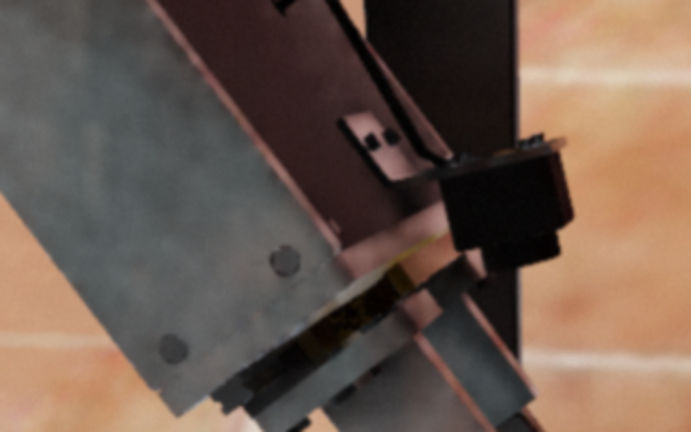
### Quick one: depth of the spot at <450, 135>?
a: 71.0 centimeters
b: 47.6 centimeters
a

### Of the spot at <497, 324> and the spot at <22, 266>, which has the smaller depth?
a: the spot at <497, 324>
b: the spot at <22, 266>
a

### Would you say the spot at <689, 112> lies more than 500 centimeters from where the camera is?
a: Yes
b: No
b

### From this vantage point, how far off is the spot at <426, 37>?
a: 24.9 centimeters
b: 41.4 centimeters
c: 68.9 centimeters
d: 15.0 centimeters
c

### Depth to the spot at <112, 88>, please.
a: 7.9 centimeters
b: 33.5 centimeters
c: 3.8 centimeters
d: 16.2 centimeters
b

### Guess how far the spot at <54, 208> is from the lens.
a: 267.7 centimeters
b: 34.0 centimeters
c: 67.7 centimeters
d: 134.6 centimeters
b

